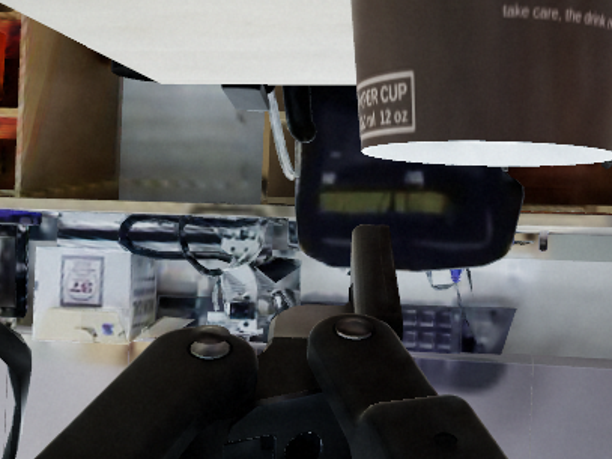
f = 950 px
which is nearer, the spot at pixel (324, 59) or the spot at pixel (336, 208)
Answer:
spot at pixel (324, 59)
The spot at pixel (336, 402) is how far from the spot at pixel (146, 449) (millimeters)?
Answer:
24
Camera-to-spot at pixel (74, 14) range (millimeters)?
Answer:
705
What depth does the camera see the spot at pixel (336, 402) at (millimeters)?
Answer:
112
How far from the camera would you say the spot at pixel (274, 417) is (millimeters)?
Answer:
117
